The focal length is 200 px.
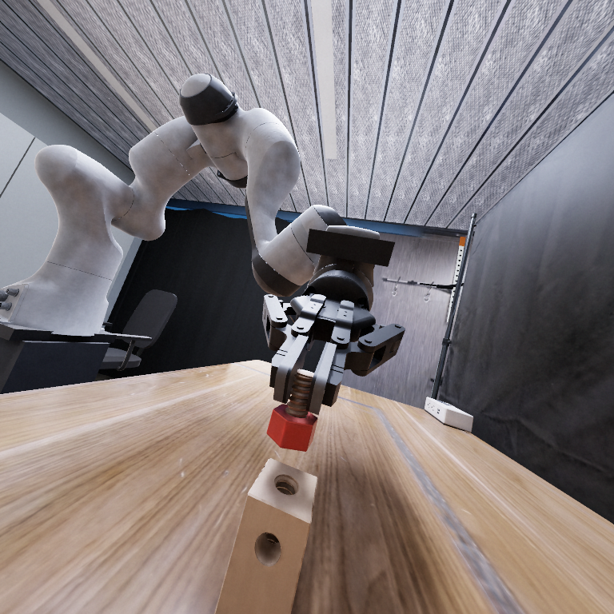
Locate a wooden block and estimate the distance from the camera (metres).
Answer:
(272,526), 0.083 metres

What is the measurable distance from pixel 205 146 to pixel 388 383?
6.567 feet

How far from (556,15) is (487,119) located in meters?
0.35

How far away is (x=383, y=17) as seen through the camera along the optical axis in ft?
2.80

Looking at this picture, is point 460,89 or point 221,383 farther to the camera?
point 460,89

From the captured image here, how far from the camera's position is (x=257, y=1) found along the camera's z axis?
90.1 cm

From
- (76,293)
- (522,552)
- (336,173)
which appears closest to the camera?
(522,552)

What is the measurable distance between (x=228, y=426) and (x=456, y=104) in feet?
5.76

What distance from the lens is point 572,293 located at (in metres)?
0.40

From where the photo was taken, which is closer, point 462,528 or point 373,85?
point 462,528

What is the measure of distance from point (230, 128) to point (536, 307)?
0.82 meters

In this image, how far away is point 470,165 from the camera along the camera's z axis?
134.2 cm

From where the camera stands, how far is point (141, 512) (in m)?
0.13

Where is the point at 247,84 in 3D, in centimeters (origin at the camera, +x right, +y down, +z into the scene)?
(-37.2, -139.0, 122.0)

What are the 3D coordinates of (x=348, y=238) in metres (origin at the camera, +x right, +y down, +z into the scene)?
(0.044, -0.072, 0.206)

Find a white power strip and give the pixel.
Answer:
(444,411)

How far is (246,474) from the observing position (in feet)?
0.60

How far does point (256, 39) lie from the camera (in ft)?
3.35

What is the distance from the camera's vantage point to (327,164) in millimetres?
1616

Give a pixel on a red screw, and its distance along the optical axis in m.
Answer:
(295,432), 0.092 m
